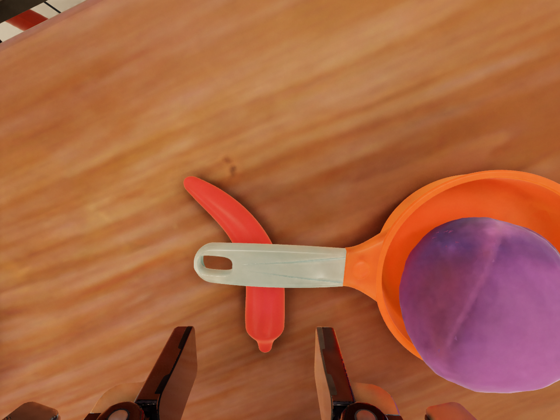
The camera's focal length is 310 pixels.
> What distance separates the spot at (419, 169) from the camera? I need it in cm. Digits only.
15.1
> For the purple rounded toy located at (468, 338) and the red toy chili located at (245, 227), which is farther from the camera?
red toy chili
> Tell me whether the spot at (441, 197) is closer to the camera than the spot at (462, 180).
no
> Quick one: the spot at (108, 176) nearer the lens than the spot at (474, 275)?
no
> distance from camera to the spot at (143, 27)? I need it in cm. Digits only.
13.8
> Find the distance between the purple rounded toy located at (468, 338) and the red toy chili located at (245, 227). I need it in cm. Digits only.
9.3
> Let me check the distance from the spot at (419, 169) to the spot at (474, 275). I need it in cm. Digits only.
6.3
